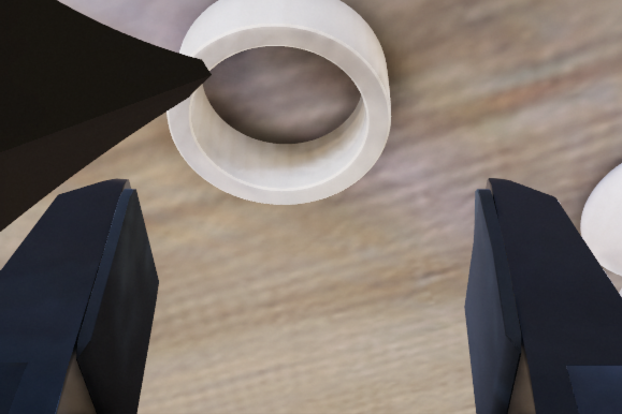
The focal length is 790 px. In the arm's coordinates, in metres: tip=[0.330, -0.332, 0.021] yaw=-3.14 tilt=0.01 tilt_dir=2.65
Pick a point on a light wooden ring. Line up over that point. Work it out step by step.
Light wooden ring: at (307, 169)
Where the gripper would land: (317, 81)
Gap right in the image ≈ -0.002 m
Gap up in the image ≈ -0.015 m
Image right, in the arm's axes = (cos(yaw), sin(yaw)) = (cos(-3.14), sin(-3.14)) = (-1.000, -0.002)
Image up, in the arm's axes = (-sin(yaw), cos(yaw)) = (0.002, -1.000)
Move = gap right × image right + gap up × image up = -0.002 × (-1.000, -0.002) + (-0.015) × (0.002, -1.000) = (0.002, 0.015) m
New position = tip + move = (0.330, -0.332) + (0.002, 0.015) = (0.332, -0.317) m
Length of the move = √(0.002² + 0.015²) = 0.015 m
Lined up to begin with (within 0.02 m)? 0.015 < 0.02, so yes
